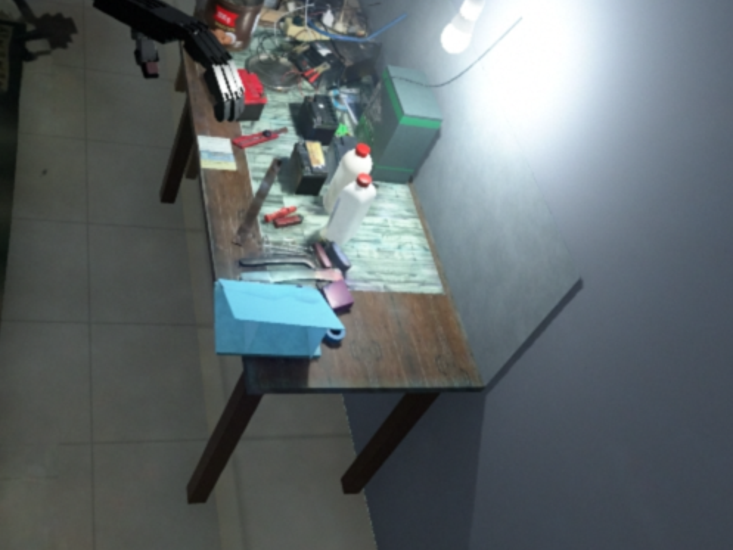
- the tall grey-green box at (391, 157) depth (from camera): 2.24 meters.
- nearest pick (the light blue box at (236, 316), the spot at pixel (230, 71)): The spot at pixel (230, 71).
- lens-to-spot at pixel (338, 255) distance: 2.04 meters.
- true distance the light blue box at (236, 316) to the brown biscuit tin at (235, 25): 1.04 meters.
